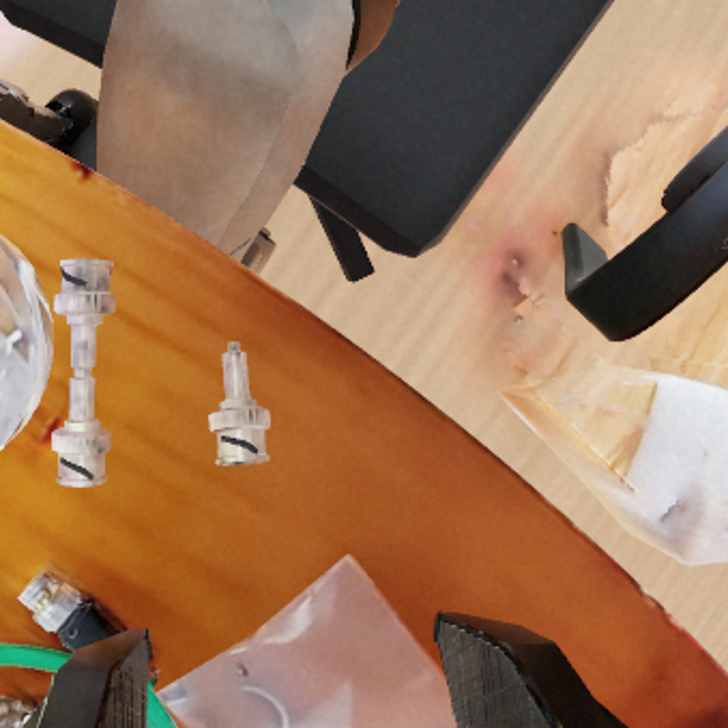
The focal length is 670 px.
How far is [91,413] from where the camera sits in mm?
151

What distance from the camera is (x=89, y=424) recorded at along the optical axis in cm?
14.8

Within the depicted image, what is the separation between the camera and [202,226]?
30.1cm

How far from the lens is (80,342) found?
148 mm

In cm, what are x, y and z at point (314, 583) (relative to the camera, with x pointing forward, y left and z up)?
(17.2, 1.3, -5.9)

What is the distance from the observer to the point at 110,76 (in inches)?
9.96

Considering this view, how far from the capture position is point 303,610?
6.73 inches

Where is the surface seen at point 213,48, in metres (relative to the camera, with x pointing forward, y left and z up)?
(0.226, 0.049, 0.119)

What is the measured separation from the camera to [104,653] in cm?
7.6

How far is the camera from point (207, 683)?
166 millimetres

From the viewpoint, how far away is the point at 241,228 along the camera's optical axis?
31.4cm

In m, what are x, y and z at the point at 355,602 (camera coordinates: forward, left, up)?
(0.174, 0.001, -0.065)
